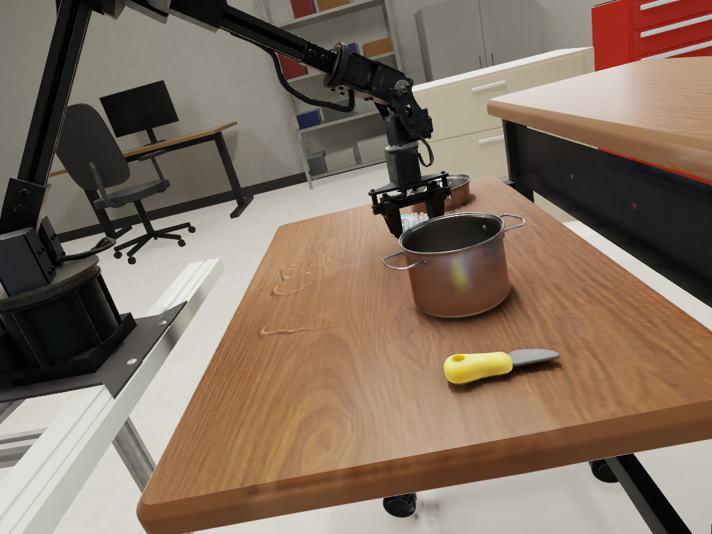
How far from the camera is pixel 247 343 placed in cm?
46.1

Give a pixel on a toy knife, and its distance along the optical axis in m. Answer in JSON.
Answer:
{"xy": [466, 368], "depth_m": 0.315}

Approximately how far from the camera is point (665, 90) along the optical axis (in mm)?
461

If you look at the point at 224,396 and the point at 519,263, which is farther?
the point at 519,263

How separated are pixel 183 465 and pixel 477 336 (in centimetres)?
24.2

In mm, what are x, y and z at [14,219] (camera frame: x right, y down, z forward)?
(-298, -41, 397)

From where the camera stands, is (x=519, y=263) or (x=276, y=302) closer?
(x=519, y=263)

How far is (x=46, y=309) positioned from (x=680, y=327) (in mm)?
506

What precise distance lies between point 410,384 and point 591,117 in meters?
0.30

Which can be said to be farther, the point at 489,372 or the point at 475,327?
the point at 475,327

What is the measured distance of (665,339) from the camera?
31.7 centimetres

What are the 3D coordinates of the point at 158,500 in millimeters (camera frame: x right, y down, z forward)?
(-129, 152, 296)

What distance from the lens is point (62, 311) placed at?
405 mm

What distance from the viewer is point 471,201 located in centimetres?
70.1

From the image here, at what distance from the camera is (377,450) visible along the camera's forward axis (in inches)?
11.39

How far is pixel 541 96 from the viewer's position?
24.97 inches

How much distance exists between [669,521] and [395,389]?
383 mm

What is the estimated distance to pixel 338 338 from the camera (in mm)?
426
